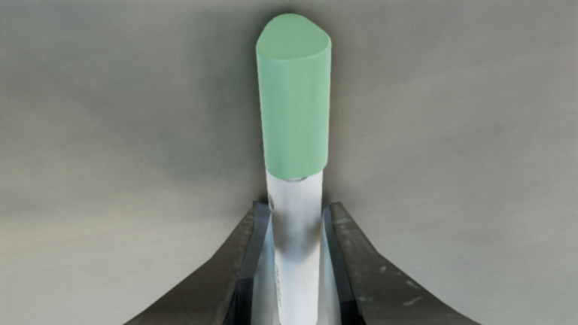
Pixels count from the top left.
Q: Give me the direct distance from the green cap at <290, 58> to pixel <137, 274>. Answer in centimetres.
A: 11.0 centimetres.
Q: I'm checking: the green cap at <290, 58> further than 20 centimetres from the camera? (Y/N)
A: N.
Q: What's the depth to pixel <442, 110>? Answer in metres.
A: 0.124 metres.
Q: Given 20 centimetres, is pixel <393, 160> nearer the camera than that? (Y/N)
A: Y.
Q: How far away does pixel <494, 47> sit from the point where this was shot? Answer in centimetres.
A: 11.0 centimetres.
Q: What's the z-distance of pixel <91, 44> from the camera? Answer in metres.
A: 0.110 metres.
